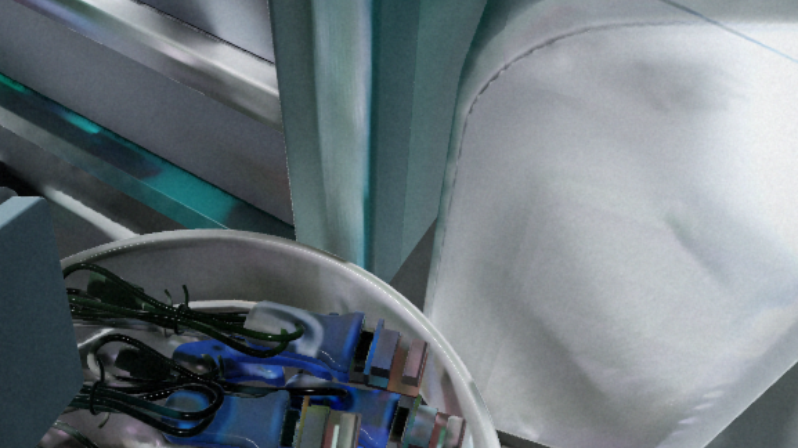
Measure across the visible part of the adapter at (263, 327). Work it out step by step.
Real span ≈ 17.7 cm
Edges: (87, 289), (425, 362)
Span in pixels = √((425 - 87)² + (362 - 289)²) = 346 px
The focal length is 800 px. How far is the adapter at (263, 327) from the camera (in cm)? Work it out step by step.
Distance from the camera = focal length · real span / span in pixels = 800 · 17.7 / 346 = 40.9 cm
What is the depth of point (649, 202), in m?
0.39
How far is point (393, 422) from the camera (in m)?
0.38
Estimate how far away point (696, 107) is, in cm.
37.1
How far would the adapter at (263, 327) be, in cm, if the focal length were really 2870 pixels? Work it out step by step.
Distance from the camera = focal length · real span / span in pixels = 2870 · 17.7 / 346 = 146.8 cm
